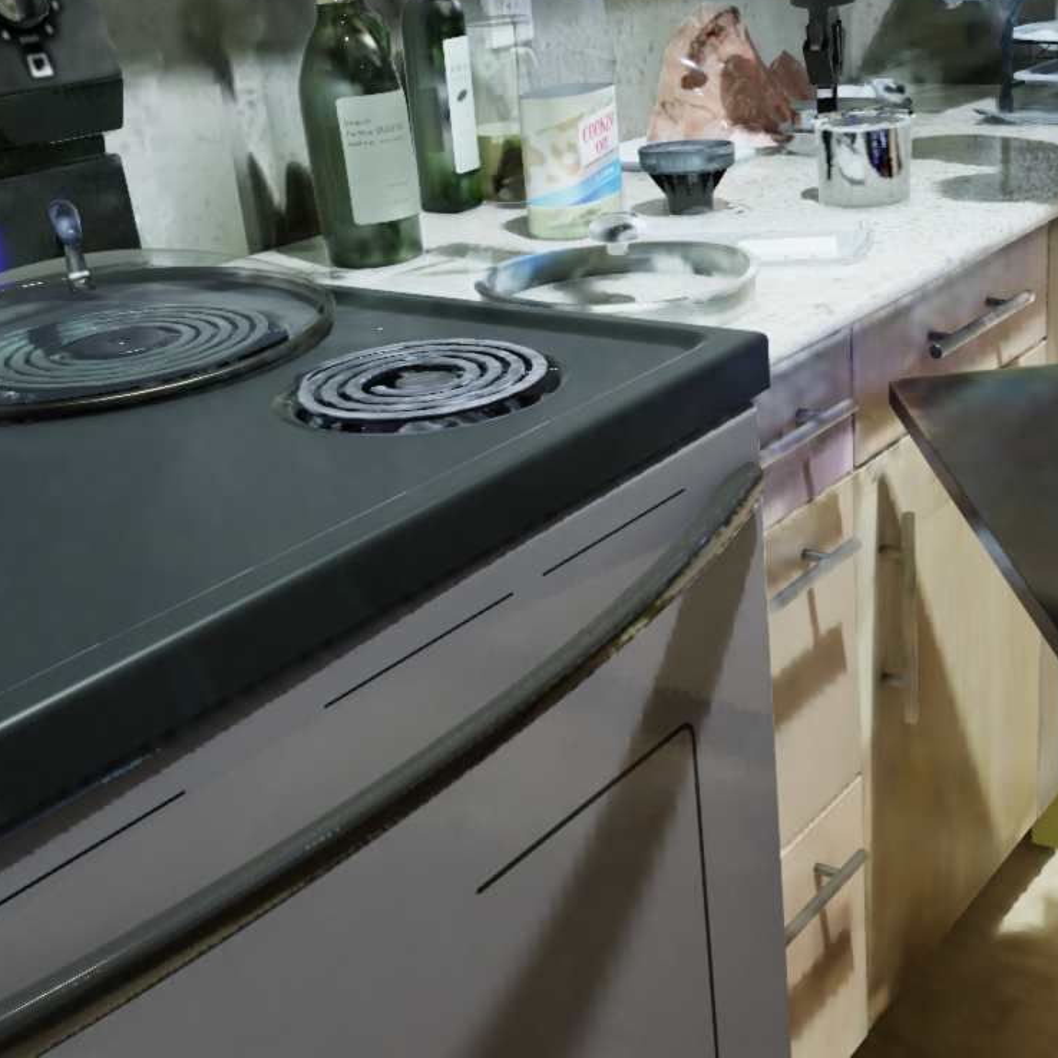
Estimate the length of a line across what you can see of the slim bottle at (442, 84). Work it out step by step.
True span ≈ 6.5 cm
Opposite edges: (407, 88), (471, 81)
Span in the image = sqrt((471 - 407)^2 + (88 - 81)^2) = 64 px
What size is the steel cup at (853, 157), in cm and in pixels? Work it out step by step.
True span ≈ 8.9 cm
Opposite edges: (817, 157), (909, 157)
Span in the image = 909 - 817 = 92 px
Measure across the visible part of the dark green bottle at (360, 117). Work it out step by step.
True span ≈ 9.2 cm
Opposite edges: (302, 128), (406, 110)
Span in the image = sqrt((406 - 302)^2 + (128 - 110)^2) = 106 px
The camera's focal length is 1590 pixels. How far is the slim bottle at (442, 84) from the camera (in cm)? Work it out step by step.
Depth = focal length * true span / span in the image = 1590 * 6.5 / 64 = 161.5 cm
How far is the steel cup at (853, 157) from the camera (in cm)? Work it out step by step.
Depth = focal length * true span / span in the image = 1590 * 8.9 / 92 = 153.8 cm
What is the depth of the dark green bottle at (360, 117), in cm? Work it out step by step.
Depth = focal length * true span / span in the image = 1590 * 9.2 / 106 = 138.0 cm
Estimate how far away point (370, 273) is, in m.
1.417
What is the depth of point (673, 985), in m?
0.986
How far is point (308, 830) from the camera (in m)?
0.615
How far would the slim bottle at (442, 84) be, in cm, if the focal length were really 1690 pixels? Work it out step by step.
Depth = focal length * true span / span in the image = 1690 * 6.5 / 64 = 171.6 cm
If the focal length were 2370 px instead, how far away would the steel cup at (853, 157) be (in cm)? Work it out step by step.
Depth = focal length * true span / span in the image = 2370 * 8.9 / 92 = 229.3 cm
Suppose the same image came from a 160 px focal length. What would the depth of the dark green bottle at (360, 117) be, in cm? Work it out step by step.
Depth = focal length * true span / span in the image = 160 * 9.2 / 106 = 13.9 cm
